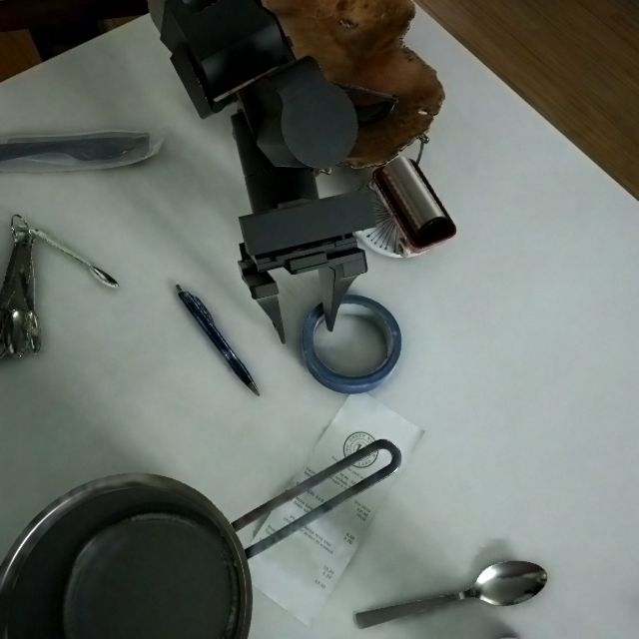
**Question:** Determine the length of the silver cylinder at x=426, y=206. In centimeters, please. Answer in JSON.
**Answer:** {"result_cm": 8.7}

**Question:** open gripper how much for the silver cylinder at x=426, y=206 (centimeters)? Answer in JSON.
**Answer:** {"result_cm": 3.2}

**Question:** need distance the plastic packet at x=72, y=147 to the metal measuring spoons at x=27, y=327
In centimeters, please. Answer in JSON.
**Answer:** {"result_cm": 20.4}

